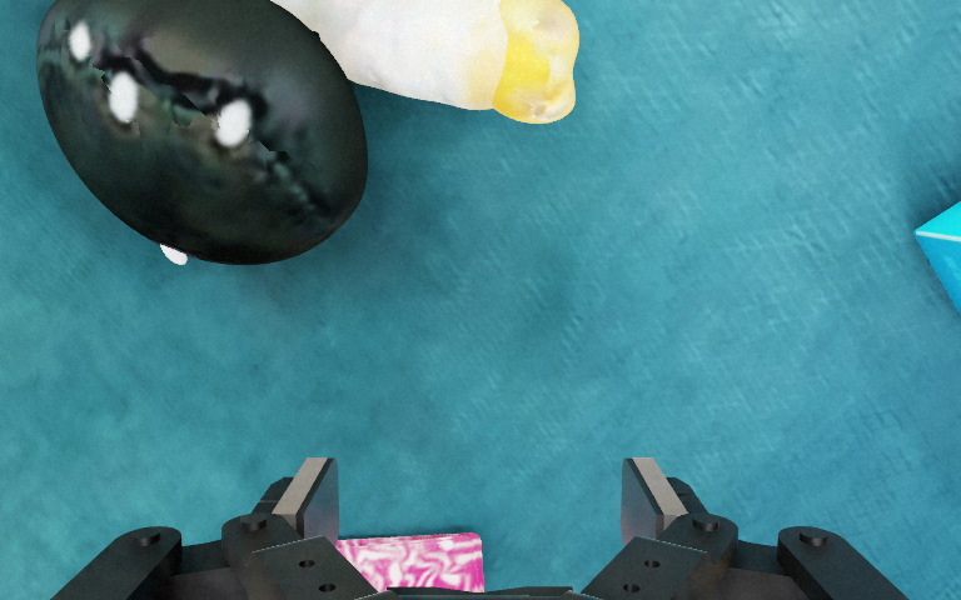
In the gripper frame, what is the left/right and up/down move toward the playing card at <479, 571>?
Left by 0 mm / down by 55 mm.
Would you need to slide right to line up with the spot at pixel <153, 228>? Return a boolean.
False
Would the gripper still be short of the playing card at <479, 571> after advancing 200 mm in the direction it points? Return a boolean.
False
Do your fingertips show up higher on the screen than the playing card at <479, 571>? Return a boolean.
True.
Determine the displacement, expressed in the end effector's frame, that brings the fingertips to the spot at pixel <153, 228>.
Left by 82 mm / up by 65 mm / forward by 11 mm.
